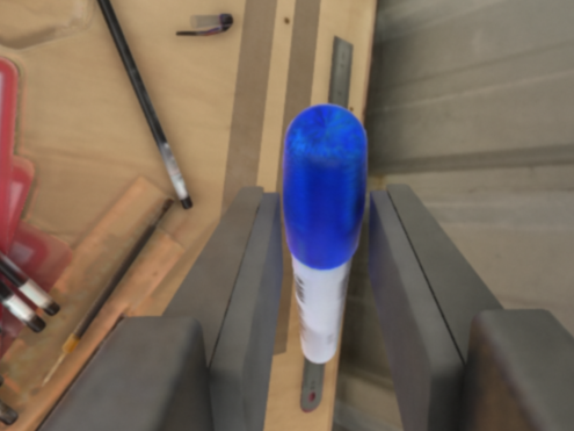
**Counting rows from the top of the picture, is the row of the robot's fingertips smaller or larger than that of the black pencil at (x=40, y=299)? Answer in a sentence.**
The row number is smaller for the robot's fingertips.

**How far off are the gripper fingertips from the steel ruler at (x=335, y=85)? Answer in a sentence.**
The gap from the gripper tips to the steel ruler at (x=335, y=85) is around 13.2 inches.

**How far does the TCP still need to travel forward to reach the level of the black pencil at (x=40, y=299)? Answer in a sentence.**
The black pencil at (x=40, y=299) lies ahead of the gripper tips, along the gripper axis, by 5.1 inches.

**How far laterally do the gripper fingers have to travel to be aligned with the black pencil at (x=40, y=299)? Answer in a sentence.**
To be in line with the black pencil at (x=40, y=299), the fingertips should slide 5.9 inches to the left.

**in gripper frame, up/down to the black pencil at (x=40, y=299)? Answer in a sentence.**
In the eye-in-hand camera, the up/down gap between the gripper's aim and the black pencil at (x=40, y=299) is 3.9 inches down.

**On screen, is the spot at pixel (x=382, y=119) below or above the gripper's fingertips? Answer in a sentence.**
The spot at pixel (x=382, y=119) appears above the gripper's fingertips in the image.

